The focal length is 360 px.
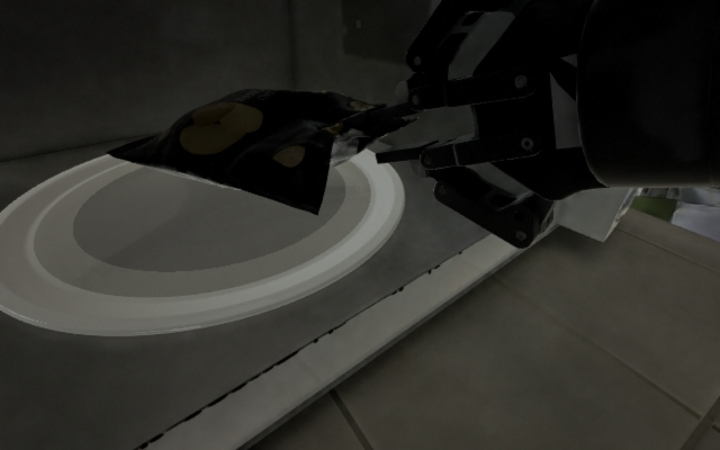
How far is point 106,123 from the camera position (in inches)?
13.99

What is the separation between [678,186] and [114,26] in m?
0.43

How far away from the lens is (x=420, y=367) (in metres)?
0.21

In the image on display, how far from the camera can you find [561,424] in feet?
0.59

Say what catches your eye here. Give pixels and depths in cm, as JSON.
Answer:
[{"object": "black packet", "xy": [258, 137], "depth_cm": 20.3}]

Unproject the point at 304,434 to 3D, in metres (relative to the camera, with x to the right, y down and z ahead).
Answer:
(-0.027, 0.103, 0.175)

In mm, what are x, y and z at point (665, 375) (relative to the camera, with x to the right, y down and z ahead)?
(177, 87, 206)

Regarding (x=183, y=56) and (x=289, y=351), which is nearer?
(x=289, y=351)

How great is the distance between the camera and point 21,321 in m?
0.17

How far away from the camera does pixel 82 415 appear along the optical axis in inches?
5.01

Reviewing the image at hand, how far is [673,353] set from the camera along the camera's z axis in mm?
218

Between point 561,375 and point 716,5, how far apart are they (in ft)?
0.61

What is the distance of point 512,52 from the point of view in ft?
0.49

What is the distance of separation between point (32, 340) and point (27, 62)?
27.8 centimetres

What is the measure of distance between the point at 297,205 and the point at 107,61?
0.30 meters

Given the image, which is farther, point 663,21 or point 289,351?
point 289,351

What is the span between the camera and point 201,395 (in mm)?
134

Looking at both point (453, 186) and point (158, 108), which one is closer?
point (453, 186)
